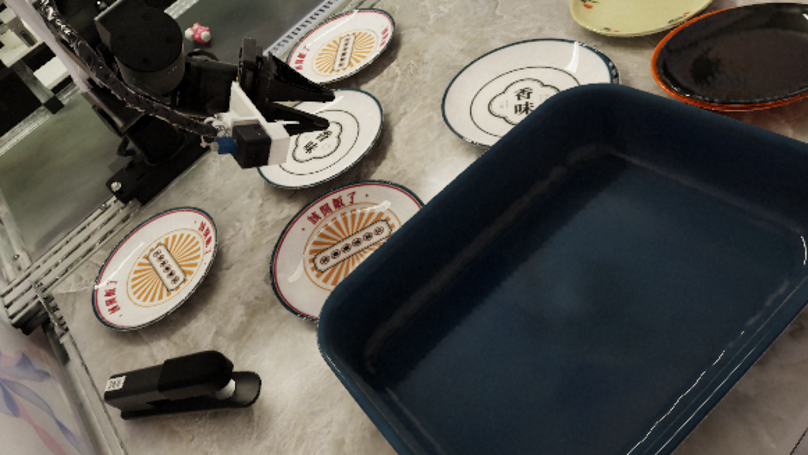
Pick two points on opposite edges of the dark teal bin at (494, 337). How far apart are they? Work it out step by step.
Real span ≈ 25.3 cm
Endpoints: (472, 161), (716, 404)
Apparent span = √((716 - 472)² + (404 - 161)²) = 344 px
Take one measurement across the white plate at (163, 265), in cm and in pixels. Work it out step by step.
Real span ≈ 17.8 cm
Endpoints: (100, 322), (209, 214)
Apparent span = √((209 - 100)² + (322 - 214)²) = 153 px
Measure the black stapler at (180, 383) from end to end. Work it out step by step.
Real span ≈ 15.1 cm
Endpoints: (104, 391), (259, 375)
Apparent span = √((259 - 104)² + (391 - 375)²) = 156 px
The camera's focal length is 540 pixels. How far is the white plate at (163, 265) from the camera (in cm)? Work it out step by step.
Depth = focal length · real span / apparent span = 540 · 17.8 / 153 = 62.8 cm
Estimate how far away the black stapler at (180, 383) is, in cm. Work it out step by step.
Depth = focal length · real span / apparent span = 540 · 15.1 / 156 = 52.3 cm
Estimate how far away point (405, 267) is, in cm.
48.4
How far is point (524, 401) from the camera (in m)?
0.412
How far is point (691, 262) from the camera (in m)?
0.429
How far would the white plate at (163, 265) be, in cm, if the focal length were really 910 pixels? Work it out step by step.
Depth = focal length · real span / apparent span = 910 · 17.8 / 153 = 105.9 cm
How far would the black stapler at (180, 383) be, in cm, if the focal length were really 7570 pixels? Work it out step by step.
Depth = focal length · real span / apparent span = 7570 · 15.1 / 156 = 732.7 cm
